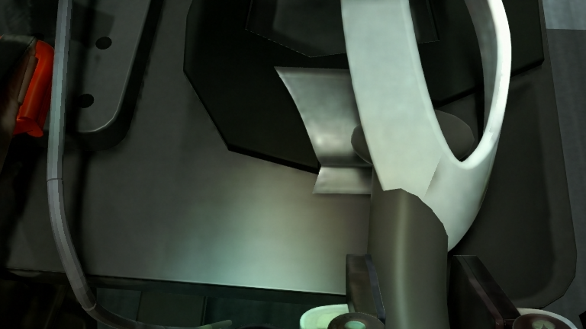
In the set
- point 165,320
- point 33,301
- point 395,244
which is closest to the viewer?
point 395,244

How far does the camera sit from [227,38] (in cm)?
22.4

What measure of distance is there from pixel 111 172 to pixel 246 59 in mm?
64

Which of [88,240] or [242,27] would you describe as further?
[242,27]

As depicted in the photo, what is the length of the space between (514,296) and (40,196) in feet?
0.52

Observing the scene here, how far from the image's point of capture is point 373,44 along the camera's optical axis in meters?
0.17

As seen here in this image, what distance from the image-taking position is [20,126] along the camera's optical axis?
0.19 metres

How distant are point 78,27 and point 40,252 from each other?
8.4 cm

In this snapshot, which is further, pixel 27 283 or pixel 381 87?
pixel 27 283

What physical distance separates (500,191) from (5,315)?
0.18 metres

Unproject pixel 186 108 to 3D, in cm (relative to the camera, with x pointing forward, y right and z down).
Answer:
(21.6, -3.9, -2.1)

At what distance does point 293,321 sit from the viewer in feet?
3.34

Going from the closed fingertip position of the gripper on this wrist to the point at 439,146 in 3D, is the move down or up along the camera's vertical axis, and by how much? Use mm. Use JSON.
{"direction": "up", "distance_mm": 39}

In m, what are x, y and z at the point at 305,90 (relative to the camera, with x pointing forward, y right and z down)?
(0.200, 0.004, -0.025)

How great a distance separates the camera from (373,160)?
0.565 ft

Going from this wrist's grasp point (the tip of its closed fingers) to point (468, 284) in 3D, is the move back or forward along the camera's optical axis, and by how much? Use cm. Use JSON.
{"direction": "back", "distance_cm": 2.0}

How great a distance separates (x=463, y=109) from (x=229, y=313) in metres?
0.88

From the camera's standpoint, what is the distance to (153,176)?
20.3 cm

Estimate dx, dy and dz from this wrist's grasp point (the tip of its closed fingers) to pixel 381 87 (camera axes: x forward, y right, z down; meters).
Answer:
(0.004, -0.007, -0.056)

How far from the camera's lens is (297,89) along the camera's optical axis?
0.657 ft

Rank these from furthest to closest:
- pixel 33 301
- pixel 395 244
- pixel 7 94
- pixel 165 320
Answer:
1. pixel 165 320
2. pixel 33 301
3. pixel 7 94
4. pixel 395 244

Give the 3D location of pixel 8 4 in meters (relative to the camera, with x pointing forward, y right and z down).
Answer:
(0.225, -0.108, -0.061)

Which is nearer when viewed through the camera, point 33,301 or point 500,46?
point 500,46

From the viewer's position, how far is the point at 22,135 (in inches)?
7.97

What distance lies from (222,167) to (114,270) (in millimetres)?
49

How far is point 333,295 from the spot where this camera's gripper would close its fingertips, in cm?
2.7

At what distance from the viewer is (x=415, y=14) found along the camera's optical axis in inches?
9.23
